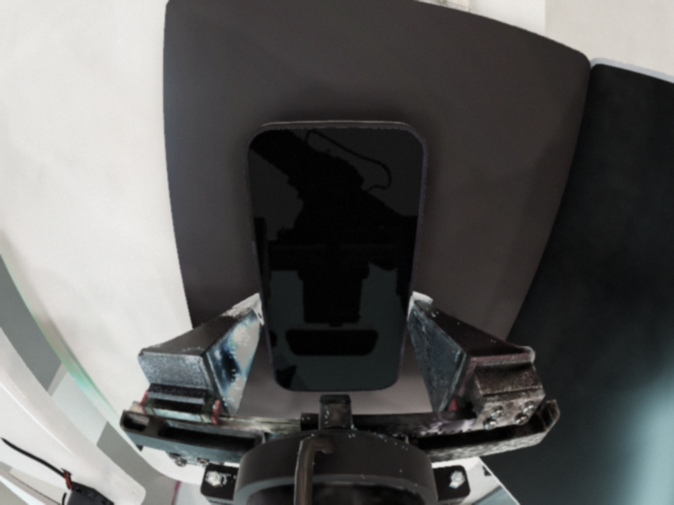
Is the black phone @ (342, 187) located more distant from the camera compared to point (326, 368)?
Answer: no
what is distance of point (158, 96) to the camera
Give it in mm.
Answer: 152 mm
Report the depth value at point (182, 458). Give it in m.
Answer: 0.112 m
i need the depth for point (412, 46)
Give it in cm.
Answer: 12.9 cm
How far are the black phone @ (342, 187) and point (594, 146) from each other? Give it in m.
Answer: 0.141 m
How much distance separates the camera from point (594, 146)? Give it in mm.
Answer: 138 mm
